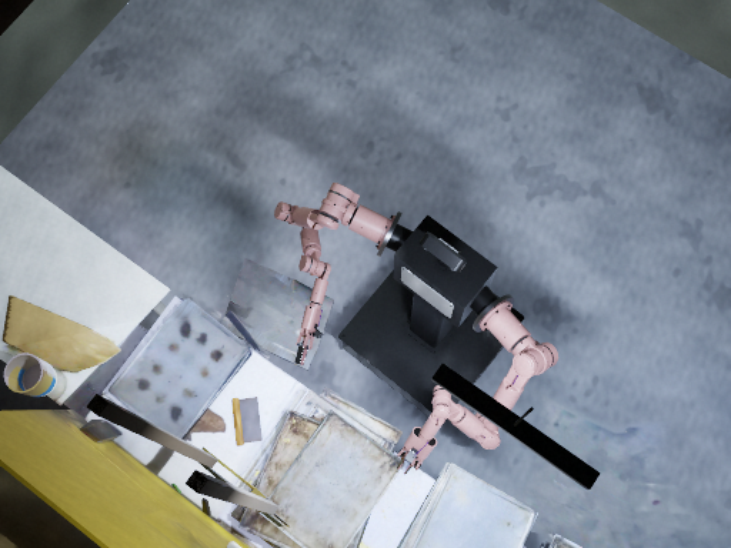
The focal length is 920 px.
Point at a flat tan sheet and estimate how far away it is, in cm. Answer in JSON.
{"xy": [33, 338], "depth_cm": 337.8}
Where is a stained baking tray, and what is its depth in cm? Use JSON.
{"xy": [291, 445], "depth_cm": 318.1}
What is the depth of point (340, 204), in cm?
308.0
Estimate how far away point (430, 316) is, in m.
3.417
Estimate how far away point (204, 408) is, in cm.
327.4
